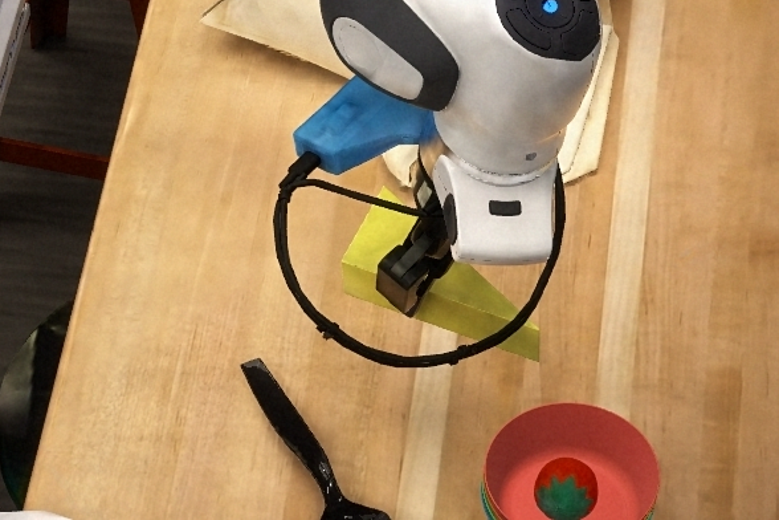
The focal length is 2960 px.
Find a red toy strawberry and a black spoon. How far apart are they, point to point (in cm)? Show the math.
Red toy strawberry: pixel (565, 492), depth ≈ 202.0 cm
Black spoon: pixel (335, 500), depth ≈ 208.5 cm
Difference in the image plane ≈ 15.5 cm
Depth difference = 208.5 - 202.0 = 6.5 cm
Straight-line distance = √(difference in the image plane² + depth difference²) = √(15.5² + 6.5²) = 16.8 cm
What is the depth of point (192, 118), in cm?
235.1
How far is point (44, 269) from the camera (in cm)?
353.7
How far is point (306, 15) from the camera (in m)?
2.344
